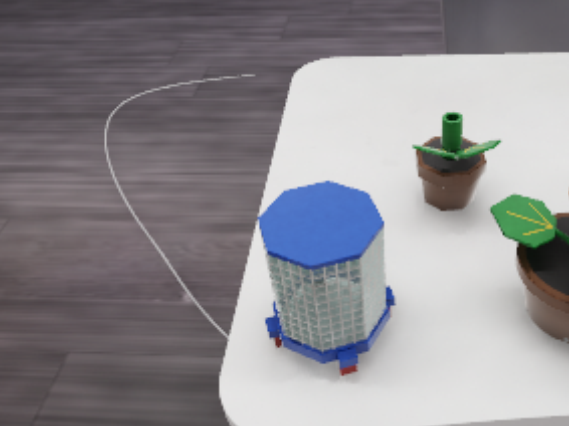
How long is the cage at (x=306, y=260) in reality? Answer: 110mm.
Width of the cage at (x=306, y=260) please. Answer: 69mm.
